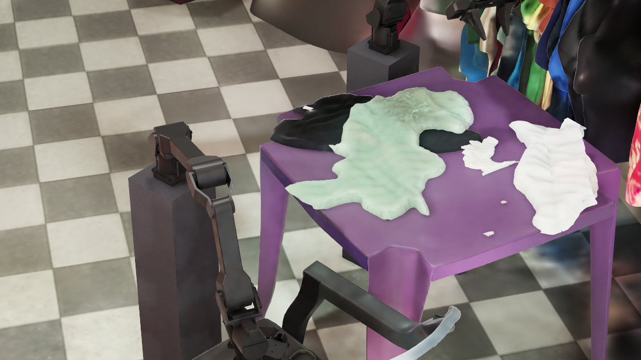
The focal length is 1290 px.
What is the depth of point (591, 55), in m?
3.089
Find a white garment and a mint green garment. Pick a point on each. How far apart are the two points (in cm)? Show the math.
White garment: at (557, 170), depth ≈ 291.1 cm
Mint green garment: at (383, 165), depth ≈ 298.0 cm
Difference in the image plane ≈ 38.8 cm
Depth difference = 298.0 - 291.1 = 6.9 cm
Straight-line distance = sqrt(difference in the image plane^2 + depth difference^2) = sqrt(38.8^2 + 6.9^2) = 39.4 cm
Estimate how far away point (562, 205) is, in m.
2.806
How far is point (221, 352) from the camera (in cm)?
288.7
